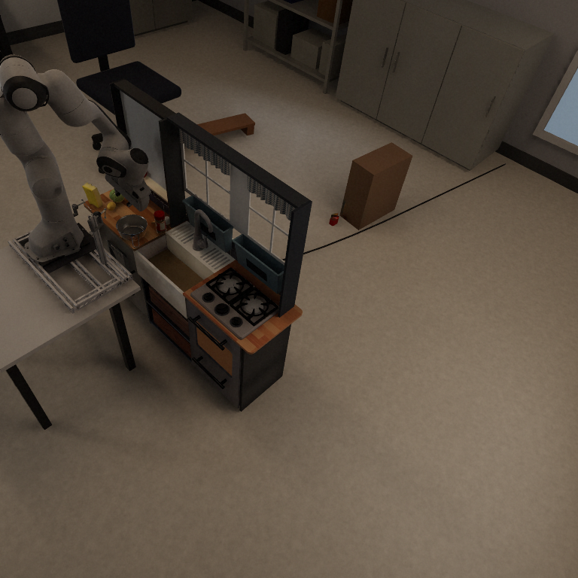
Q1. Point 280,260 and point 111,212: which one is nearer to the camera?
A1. point 280,260

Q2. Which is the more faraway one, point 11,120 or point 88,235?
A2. point 88,235

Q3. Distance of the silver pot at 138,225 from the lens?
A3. about 211 cm

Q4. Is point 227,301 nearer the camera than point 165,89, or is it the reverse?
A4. point 227,301

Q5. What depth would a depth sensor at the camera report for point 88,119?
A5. about 164 cm

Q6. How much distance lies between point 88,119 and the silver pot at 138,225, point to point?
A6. about 56 cm

